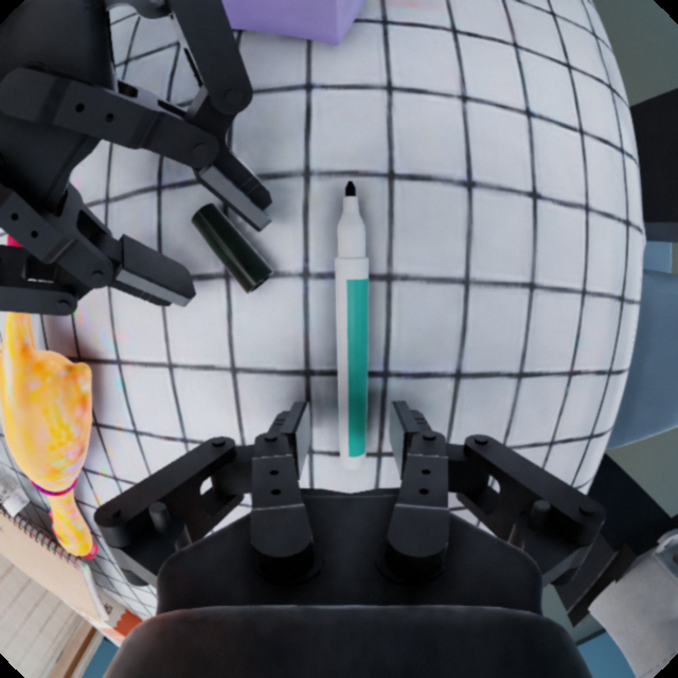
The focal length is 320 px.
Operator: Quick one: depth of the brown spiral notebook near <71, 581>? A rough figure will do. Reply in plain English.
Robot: The brown spiral notebook near <71, 581> lies at roughly 18 centimeters from the camera.
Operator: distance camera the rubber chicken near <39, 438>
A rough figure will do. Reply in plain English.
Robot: The range from the camera to the rubber chicken near <39, 438> is 11 centimeters.
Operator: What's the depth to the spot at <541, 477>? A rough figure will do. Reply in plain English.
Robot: Along the camera's viewing axis, the spot at <541, 477> is 7 centimeters out.
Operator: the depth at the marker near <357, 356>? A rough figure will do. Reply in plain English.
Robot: From the lens, the marker near <357, 356> is about 14 centimeters away.
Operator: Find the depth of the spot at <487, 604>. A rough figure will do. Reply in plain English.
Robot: In camera coordinates, the spot at <487, 604> has a depth of 4 centimeters.
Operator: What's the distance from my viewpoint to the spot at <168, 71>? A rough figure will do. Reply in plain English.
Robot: Measured from the camera, the spot at <168, 71> is 11 centimeters away.
